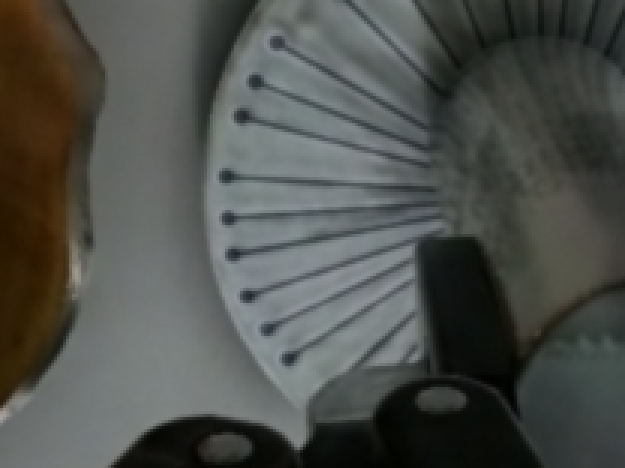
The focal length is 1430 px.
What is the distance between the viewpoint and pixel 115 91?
217 mm

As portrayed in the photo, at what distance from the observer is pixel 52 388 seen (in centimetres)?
23.5

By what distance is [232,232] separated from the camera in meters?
0.22

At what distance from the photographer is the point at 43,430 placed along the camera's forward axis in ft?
0.78

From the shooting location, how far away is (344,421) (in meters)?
0.13

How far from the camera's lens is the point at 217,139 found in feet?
0.69

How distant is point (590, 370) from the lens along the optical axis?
13.4cm

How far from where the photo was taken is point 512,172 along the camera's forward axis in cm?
16.4

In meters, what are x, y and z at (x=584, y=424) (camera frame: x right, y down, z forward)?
(0.026, 0.018, 0.136)

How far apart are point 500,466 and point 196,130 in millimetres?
118

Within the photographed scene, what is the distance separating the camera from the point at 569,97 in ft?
0.58

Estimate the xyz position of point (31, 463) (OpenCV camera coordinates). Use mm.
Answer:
(-46, 38, 240)

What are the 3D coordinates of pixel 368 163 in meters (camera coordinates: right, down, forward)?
(0.008, -0.011, 0.213)

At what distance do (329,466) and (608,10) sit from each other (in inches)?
4.13
